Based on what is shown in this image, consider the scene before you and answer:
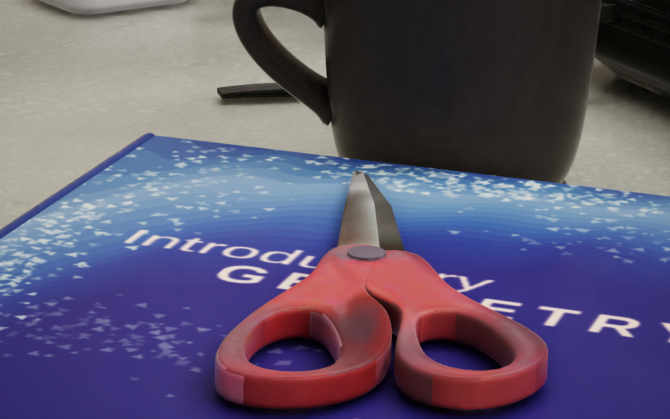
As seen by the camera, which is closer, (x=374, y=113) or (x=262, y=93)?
(x=374, y=113)

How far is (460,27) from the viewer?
752 millimetres

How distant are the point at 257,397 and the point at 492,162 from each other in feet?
0.722

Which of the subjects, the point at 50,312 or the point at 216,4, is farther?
the point at 216,4

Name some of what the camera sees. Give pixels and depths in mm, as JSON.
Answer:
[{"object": "red handled scissors", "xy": [356, 316], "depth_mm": 603}]

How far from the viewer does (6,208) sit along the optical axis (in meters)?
0.780

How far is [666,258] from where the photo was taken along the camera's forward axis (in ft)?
2.225

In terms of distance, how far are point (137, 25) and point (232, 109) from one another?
0.126 metres

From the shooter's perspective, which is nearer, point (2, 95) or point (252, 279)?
point (252, 279)

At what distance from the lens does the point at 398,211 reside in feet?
2.332

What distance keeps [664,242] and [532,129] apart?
0.091 m

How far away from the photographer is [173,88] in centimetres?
91.7

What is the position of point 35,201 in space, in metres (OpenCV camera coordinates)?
(-0.093, -0.002, 0.787)

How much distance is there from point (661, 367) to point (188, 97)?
0.339 metres

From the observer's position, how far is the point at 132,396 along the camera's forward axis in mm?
576

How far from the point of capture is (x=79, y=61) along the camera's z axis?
3.118 feet

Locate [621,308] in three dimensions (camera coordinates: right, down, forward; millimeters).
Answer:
(72, 25, 640)

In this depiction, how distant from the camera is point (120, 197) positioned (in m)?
0.717
